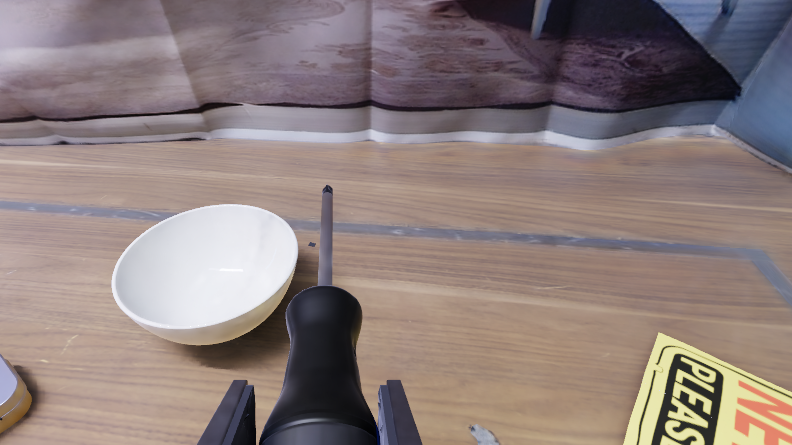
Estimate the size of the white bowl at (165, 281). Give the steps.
Actual span ≈ 13.8 cm
Opposite edges: (113, 274), (292, 274)
Span in pixels = 292 − 113 = 179 px
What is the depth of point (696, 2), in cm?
49.0
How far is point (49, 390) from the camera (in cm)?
32.6
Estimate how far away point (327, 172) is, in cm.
56.8
